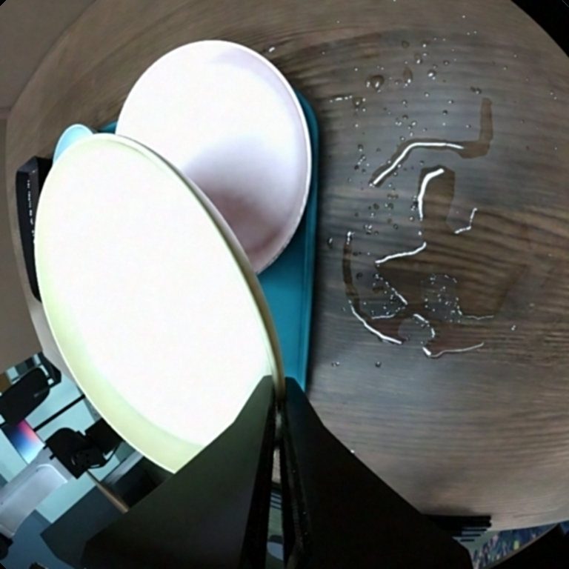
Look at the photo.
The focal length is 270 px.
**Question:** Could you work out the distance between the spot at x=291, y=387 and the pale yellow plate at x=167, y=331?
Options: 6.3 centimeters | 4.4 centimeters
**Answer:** 6.3 centimeters

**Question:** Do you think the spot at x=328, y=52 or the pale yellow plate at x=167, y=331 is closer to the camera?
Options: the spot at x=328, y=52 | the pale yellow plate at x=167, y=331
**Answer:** the pale yellow plate at x=167, y=331

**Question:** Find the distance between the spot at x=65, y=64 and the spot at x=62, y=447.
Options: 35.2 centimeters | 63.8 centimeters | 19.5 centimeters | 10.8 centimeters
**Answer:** 63.8 centimeters

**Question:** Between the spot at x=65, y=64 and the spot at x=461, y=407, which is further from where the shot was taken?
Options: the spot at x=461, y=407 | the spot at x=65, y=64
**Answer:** the spot at x=65, y=64

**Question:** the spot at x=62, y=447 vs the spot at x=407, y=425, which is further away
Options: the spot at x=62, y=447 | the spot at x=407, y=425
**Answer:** the spot at x=62, y=447

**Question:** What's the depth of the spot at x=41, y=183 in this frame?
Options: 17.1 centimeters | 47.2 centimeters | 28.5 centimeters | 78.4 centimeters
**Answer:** 28.5 centimeters

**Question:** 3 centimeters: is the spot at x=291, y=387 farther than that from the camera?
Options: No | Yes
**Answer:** Yes

